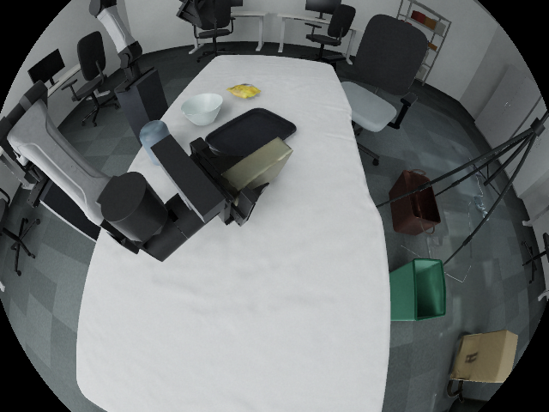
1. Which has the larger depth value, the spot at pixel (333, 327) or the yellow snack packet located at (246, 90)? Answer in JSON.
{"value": "yellow snack packet located at (246, 90)"}
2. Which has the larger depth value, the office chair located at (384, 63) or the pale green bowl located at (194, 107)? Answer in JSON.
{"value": "office chair"}
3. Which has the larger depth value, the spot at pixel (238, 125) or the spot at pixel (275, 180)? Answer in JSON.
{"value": "spot at pixel (238, 125)"}
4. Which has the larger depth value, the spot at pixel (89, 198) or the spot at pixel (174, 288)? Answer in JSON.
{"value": "spot at pixel (174, 288)"}
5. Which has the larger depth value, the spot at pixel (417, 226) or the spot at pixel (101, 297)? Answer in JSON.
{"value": "spot at pixel (417, 226)"}
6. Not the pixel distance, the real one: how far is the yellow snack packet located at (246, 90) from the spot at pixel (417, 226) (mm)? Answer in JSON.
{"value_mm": 1234}
